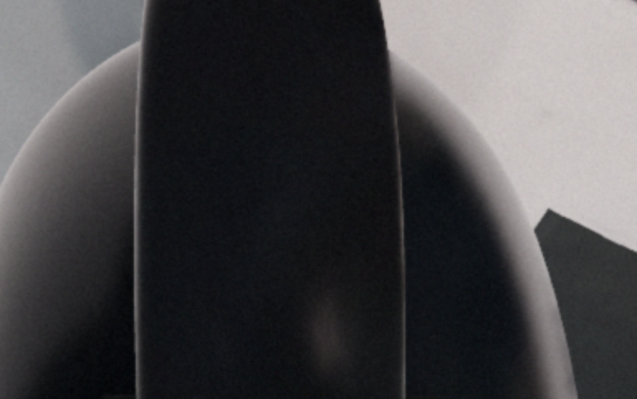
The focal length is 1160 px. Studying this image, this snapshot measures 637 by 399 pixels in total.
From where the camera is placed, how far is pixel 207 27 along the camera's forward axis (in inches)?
6.06

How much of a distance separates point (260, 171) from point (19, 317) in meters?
0.101

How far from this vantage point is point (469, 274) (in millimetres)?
231

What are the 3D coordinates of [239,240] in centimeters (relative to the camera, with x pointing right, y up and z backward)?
(-1.0, -0.5, -14.2)

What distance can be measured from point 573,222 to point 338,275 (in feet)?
0.970

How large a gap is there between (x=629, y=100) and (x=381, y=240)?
0.926 ft

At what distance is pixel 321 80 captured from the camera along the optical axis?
149 mm

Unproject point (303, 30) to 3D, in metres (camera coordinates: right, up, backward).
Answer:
(-0.002, 0.022, -0.153)

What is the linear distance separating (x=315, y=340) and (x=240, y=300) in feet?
0.034

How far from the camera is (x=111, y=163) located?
24.9 cm

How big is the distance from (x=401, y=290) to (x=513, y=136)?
0.270 meters

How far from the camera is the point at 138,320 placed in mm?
147

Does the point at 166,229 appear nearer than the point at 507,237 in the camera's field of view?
Yes

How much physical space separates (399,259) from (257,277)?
0.062 feet

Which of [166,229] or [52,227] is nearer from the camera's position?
[166,229]

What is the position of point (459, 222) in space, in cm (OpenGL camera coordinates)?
(3.0, -0.5, -24.5)

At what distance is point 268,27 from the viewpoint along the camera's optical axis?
0.153 m

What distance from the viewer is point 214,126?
146 mm

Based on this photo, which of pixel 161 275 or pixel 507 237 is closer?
pixel 161 275

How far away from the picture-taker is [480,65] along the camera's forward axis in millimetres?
399

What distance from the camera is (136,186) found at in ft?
0.489
